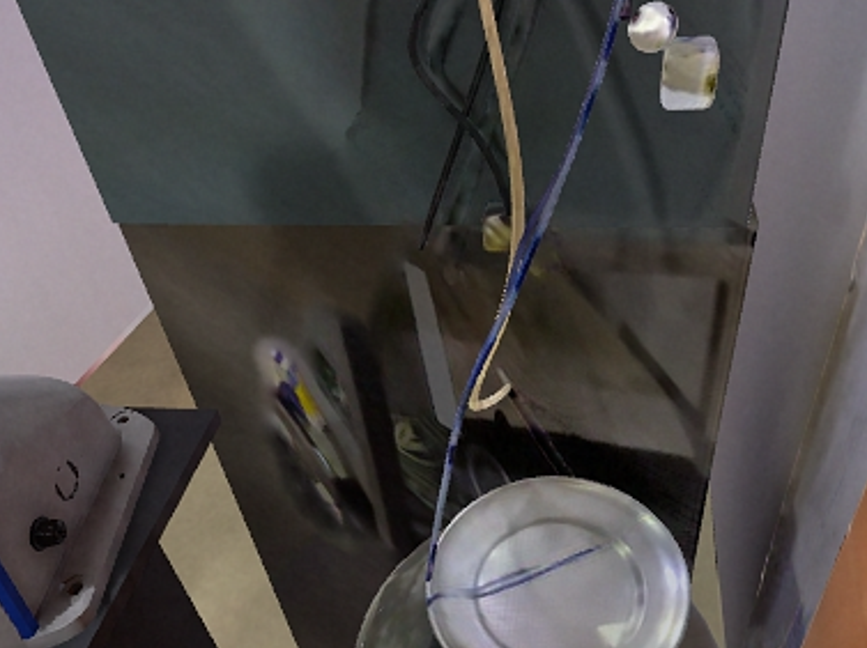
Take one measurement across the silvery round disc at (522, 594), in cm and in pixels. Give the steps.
Physical size ≈ 21.9 cm
Endpoints: (426, 594), (692, 594)
Size in the image = 692 − 426 = 266 px
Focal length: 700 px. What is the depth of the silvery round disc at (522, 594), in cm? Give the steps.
Depth = focal length × physical size / size in the image = 700 × 21.9 / 266 = 57.6 cm
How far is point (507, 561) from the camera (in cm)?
63.7
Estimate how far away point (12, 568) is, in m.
0.35
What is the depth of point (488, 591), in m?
0.62
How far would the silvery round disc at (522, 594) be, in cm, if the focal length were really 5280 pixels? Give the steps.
Depth = focal length × physical size / size in the image = 5280 × 21.9 / 266 = 434.7 cm
